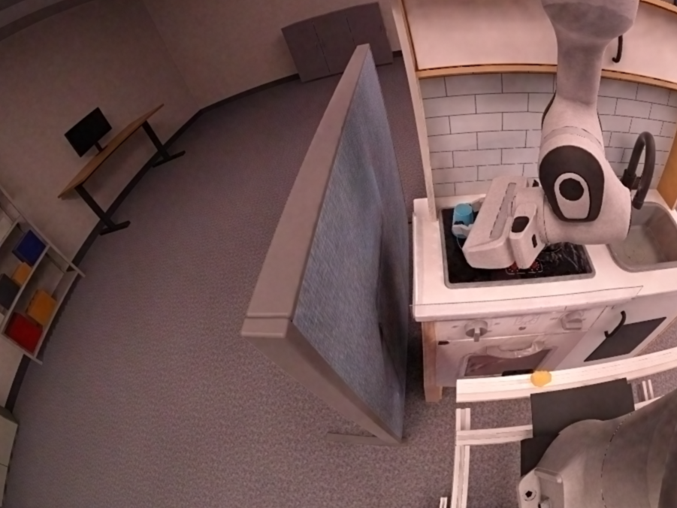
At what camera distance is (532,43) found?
0.29 m

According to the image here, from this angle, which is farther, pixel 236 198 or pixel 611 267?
pixel 236 198

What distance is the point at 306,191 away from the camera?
1.109 feet

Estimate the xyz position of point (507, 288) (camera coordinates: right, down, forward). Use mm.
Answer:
(271, 53, 434)

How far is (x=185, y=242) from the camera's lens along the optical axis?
2010mm

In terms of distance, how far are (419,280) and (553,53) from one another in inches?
16.75

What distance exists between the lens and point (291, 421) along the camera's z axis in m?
1.00

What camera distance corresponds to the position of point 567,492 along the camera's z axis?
0.16m

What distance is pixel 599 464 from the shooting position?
0.14m

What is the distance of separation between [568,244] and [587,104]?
10.13 inches

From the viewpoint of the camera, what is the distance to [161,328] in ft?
4.98

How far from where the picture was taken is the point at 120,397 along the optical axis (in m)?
1.27

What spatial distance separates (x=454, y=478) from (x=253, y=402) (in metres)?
0.98

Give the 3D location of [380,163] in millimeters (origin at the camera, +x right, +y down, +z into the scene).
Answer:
(110, -238, 772)

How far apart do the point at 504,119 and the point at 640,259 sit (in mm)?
427

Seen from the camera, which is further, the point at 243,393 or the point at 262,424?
the point at 243,393

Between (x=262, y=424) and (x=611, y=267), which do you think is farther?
(x=262, y=424)
